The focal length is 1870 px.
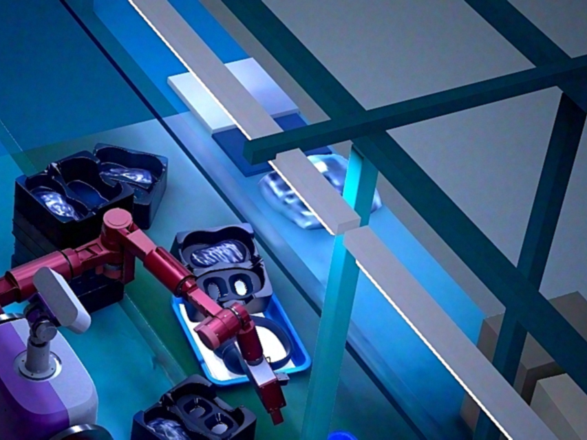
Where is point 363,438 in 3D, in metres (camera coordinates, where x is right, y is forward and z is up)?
(0.159, 4.238, -0.494)

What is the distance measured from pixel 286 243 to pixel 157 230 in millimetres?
328

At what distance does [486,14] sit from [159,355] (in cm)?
121.5

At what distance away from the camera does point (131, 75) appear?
5.22 m

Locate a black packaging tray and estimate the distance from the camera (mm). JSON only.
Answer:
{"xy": [239, 416], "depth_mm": 4152}

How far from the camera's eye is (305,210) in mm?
4801

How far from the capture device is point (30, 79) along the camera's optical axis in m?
5.15

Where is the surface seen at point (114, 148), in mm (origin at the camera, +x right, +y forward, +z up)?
(-461, 4823, 185)

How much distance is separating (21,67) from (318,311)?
47.85 inches

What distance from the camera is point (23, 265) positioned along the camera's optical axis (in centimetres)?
395.0

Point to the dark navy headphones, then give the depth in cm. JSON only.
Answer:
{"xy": [275, 331], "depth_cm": 445.4}

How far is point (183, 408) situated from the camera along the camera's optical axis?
163.97 inches

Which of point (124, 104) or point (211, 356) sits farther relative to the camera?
point (124, 104)

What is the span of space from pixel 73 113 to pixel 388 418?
4.366ft

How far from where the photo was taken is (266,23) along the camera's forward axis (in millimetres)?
3501

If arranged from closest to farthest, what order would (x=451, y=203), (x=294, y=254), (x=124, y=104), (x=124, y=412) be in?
(x=451, y=203) → (x=124, y=412) → (x=294, y=254) → (x=124, y=104)

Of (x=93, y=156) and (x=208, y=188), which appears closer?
(x=93, y=156)

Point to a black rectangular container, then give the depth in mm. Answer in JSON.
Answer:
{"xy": [217, 417], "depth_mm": 4165}

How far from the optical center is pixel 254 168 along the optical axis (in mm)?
4940

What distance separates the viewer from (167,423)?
4.12 meters
